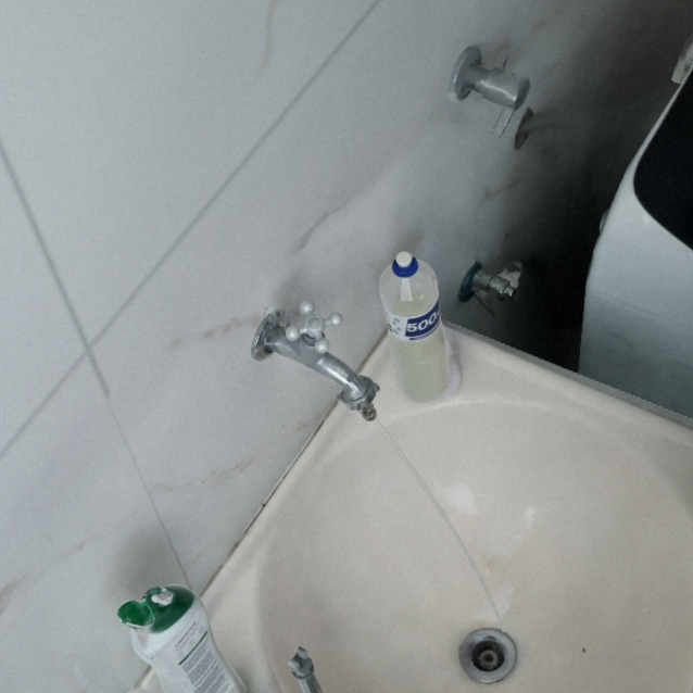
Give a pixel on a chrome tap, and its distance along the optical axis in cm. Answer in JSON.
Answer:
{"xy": [353, 390], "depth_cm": 126.8}

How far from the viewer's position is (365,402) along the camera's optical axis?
1271 millimetres

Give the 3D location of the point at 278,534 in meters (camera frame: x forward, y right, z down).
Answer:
(1.476, -0.072, 0.199)

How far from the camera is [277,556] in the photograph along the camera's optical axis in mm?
1475

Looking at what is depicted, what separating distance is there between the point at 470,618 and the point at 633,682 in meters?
0.21

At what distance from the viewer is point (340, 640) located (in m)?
1.52

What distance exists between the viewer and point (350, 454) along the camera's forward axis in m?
1.53

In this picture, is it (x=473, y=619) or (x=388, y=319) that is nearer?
(x=388, y=319)

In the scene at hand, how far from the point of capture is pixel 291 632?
1468 millimetres

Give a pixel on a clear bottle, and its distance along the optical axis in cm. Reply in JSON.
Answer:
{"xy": [414, 311], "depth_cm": 139.4}

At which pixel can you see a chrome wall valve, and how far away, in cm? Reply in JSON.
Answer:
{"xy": [518, 86], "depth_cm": 141.6}

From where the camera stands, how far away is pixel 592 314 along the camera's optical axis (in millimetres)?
1700

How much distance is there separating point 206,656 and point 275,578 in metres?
0.24

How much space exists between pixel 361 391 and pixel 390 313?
161 mm

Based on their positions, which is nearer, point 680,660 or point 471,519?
point 680,660

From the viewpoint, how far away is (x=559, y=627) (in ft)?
5.04

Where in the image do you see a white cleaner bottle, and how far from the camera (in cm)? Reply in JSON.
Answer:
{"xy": [173, 627], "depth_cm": 116.3}

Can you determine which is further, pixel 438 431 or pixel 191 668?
pixel 438 431

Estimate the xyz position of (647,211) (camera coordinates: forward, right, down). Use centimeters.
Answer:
(152.8, 33.0, -14.8)

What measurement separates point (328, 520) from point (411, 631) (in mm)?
157

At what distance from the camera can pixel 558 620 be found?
5.051 ft
